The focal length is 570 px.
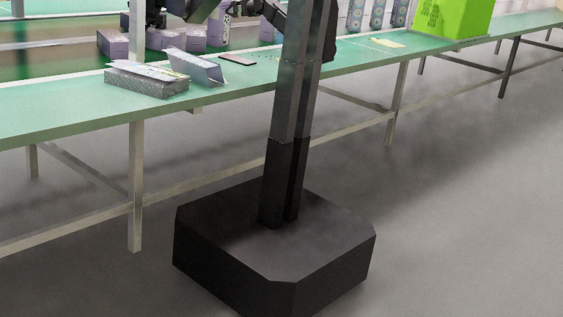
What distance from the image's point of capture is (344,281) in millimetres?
2119

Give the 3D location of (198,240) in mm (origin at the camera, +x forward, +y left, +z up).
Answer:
(2041, 299, -294)

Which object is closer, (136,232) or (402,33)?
(136,232)

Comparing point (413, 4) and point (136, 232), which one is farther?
point (413, 4)

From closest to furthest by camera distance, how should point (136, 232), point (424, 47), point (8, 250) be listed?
point (8, 250), point (136, 232), point (424, 47)

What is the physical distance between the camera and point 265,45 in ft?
8.425

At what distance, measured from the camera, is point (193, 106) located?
1769 millimetres

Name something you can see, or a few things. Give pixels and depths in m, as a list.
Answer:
- phone [229,58]: 2.219 m
- flat lilac box [123,65]: 1.797 m

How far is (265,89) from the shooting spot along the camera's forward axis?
6.573 feet

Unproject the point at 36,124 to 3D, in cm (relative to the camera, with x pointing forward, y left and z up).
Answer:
(143.4, 61.9, 8.6)

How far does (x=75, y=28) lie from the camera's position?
2.429m

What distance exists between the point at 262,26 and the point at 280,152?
86.4cm

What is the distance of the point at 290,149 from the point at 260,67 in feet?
1.240

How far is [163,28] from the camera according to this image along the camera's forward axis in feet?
8.626

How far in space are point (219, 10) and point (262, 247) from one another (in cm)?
101.4

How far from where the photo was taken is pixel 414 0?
3.356 metres

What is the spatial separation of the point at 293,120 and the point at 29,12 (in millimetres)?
1437

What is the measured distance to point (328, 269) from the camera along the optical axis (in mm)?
1984
